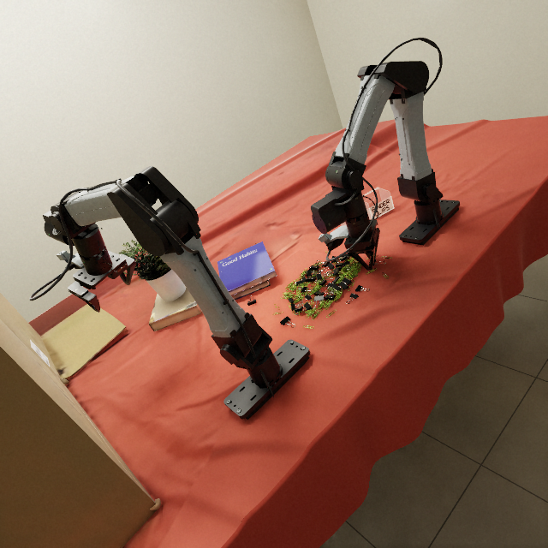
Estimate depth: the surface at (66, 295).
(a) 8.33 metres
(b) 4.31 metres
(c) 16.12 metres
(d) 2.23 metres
d
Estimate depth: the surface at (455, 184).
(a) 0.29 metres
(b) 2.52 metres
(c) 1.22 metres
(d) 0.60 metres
c
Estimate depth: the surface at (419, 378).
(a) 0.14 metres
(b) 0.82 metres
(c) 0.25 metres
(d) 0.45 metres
b
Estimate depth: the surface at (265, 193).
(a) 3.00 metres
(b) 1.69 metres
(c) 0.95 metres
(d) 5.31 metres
b
